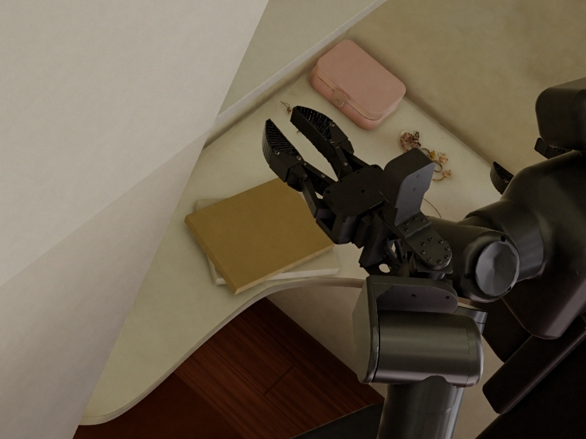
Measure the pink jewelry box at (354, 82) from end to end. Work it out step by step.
Actual size ≈ 16.7 cm
Edge pixels: (322, 56), (391, 113)
Size in the image = √((391 - 322)² + (113 - 56)²) = 89 px
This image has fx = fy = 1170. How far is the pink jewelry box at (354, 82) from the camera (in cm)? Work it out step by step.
Distance from the camera = focal length × actual size / size in the image = 1170 × 16.7 / 89 = 219.5 cm
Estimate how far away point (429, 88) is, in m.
2.176
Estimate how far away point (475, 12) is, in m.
2.012
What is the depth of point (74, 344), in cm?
133.6
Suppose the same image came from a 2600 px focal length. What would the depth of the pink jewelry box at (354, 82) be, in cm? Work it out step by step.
Distance from the camera = focal length × actual size / size in the image = 2600 × 16.7 / 89 = 487.9 cm
